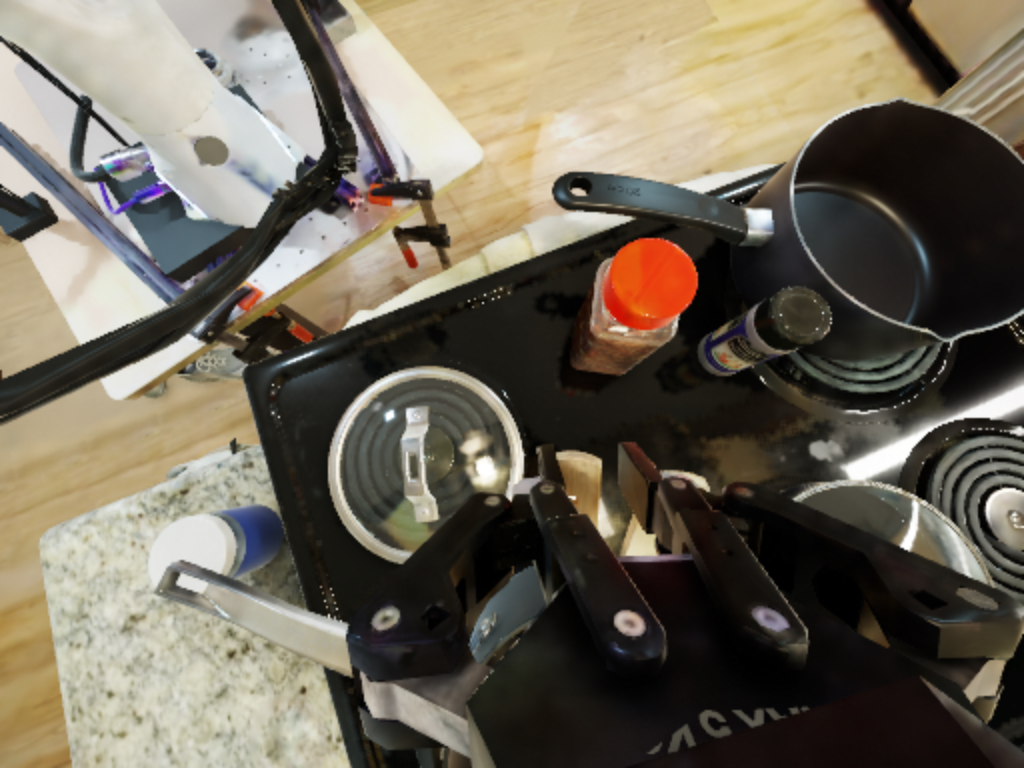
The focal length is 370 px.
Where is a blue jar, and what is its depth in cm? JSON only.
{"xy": [245, 521], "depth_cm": 34.8}
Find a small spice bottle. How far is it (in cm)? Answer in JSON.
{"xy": [725, 353], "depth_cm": 33.1}
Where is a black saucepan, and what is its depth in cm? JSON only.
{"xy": [903, 237], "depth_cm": 38.1}
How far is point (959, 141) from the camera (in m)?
0.317
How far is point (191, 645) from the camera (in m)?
0.373
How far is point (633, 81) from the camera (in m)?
1.541
